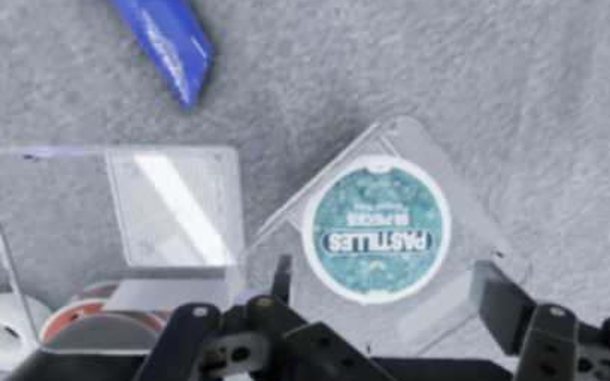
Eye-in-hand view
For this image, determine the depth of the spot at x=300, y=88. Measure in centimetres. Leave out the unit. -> 22.2
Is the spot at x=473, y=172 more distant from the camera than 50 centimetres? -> no
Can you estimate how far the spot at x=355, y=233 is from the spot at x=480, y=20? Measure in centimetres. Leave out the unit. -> 13.4
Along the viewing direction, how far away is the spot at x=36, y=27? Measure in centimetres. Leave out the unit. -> 22.2
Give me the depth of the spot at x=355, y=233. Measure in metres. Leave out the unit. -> 0.190
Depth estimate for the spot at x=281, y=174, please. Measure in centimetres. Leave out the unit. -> 23.5
